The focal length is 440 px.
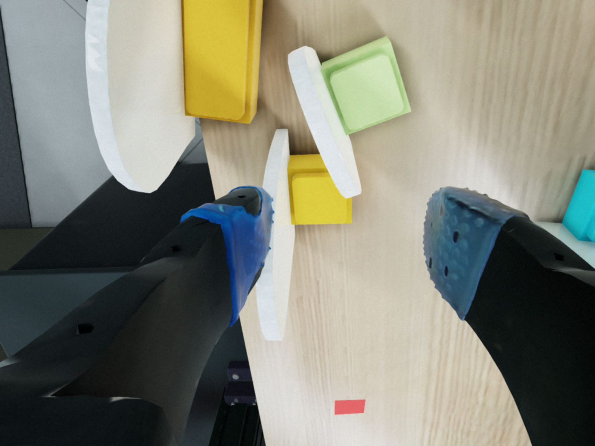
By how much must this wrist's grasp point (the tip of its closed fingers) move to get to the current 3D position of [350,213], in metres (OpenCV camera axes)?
(0.014, 0.003, 0.104)

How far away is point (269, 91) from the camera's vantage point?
220 millimetres

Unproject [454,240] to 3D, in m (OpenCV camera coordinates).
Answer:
(0.036, 0.004, 0.102)

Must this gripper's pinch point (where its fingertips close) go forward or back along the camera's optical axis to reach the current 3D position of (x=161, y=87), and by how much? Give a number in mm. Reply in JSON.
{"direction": "forward", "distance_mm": 47}

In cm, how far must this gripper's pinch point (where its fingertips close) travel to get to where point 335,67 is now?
9.2

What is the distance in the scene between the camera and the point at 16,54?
3.181 ft

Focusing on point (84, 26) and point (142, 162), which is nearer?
point (142, 162)

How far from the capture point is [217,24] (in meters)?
0.184

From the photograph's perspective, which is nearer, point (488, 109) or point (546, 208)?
point (488, 109)

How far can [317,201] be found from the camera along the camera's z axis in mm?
220

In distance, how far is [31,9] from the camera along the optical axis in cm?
92.0

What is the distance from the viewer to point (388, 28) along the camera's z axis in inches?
7.92

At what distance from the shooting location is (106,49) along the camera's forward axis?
0.388 ft

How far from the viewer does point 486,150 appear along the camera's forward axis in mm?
225

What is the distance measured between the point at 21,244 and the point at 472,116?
3.773 ft

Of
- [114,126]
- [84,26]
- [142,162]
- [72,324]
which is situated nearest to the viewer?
[72,324]

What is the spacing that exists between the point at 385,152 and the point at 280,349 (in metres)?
0.156

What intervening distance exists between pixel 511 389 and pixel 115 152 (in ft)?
0.398

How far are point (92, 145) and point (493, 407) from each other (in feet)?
3.369

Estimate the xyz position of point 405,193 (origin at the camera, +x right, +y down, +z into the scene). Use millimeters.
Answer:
(58, -16, 241)

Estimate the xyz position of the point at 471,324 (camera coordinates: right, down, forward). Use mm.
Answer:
(41, 24, 105)

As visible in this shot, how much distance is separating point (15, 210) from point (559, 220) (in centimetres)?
128.1

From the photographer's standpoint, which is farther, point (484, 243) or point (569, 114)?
point (569, 114)

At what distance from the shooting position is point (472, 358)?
0.296 meters

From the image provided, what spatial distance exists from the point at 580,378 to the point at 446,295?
3.9 centimetres

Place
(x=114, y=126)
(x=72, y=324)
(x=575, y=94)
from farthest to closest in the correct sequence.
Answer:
(x=575, y=94)
(x=114, y=126)
(x=72, y=324)

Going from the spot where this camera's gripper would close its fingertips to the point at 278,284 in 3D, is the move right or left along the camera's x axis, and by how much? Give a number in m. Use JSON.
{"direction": "left", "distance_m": 0.020}
